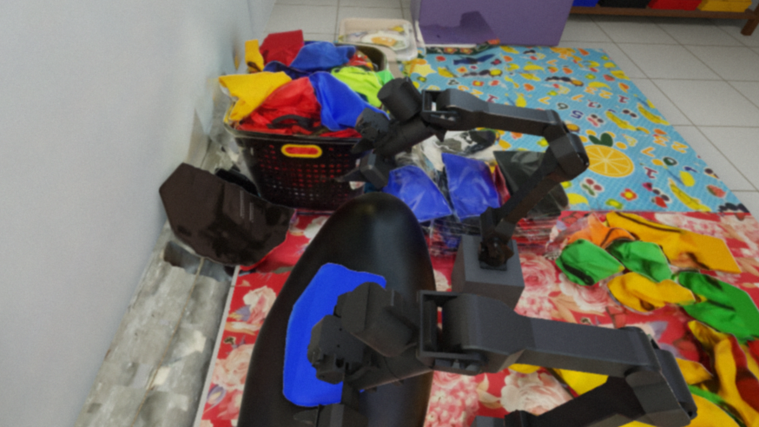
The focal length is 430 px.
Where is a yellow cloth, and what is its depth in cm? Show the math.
Pixel: (250, 94)
Endpoints: (230, 98), (291, 81)
Size in pixels = √((291 − 230)² + (98 − 81)²) = 63 px
Physical size ≈ 17.5 cm
Distance = focal length × physical size / size in pixels = 430 × 17.5 / 63 = 119.4 cm
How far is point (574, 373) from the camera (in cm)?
103.0
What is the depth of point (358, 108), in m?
1.16
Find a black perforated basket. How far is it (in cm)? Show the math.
Pixel: (341, 142)
Endpoints: (237, 147), (364, 185)
Size in pixels = √((364 − 237)² + (185 − 147)²) = 133 px
Physical size ≈ 38.8 cm
Distance = focal length × physical size / size in pixels = 430 × 38.8 / 133 = 125.4 cm
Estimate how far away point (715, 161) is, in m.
1.71
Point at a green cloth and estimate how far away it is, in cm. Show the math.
Pixel: (580, 267)
Endpoints: (574, 282), (601, 248)
Size in pixels = √((601 − 574)² + (282 − 248)²) = 43 px
Physical size ≈ 12.9 cm
Distance = focal length × physical size / size in pixels = 430 × 12.9 / 43 = 129.0 cm
